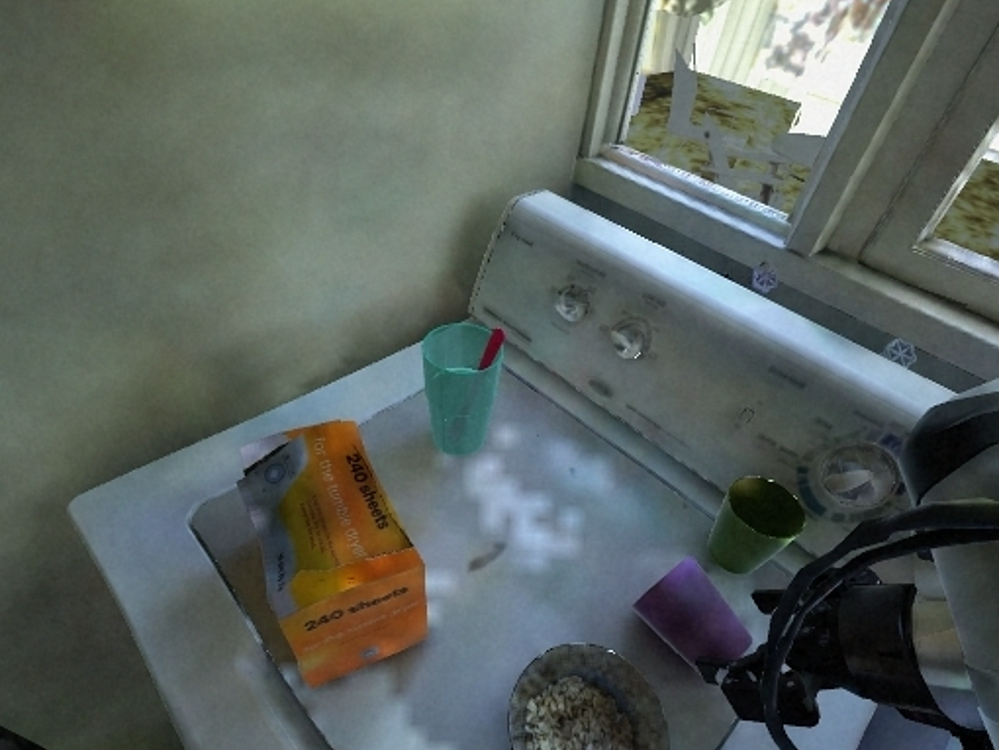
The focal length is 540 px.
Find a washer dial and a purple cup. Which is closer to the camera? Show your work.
Washer dial: pixel (868, 474), depth ~ 52.4 cm
Purple cup: pixel (710, 635), depth ~ 46.5 cm
Compare the depths: 46.5 < 52.4
Closer to the camera: purple cup
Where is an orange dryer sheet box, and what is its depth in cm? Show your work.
Position in the image: (335, 537)
Endpoints: (280, 432), (378, 659)
Size in the image = sqrt((378 - 280)**2 + (659 - 432)**2) = 247 px
Actual size ~ 21.3 cm
Depth = focal length * actual size / size in the image = 540 * 21.3 / 247 = 46.6 cm
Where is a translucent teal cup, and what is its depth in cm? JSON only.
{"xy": [455, 375], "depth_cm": 54.7}
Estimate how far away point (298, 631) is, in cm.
38.5
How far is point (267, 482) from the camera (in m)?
0.46
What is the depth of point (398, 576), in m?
0.40
